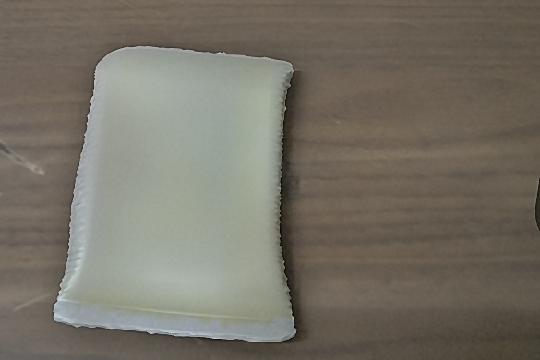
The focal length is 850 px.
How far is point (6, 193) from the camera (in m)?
0.320
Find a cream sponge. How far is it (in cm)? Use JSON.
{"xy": [150, 181], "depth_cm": 30.5}
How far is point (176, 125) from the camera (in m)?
0.314
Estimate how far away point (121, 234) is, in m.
0.294
